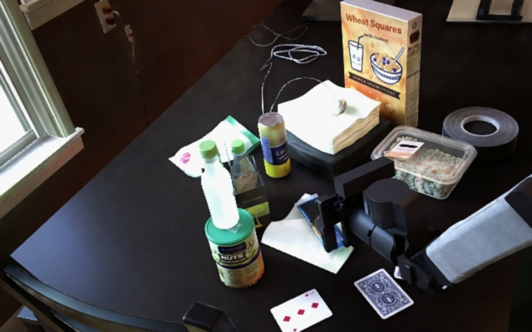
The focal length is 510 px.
**What width must the gripper clear to close on the frosted bottle at (223, 197)?**
4.6cm.

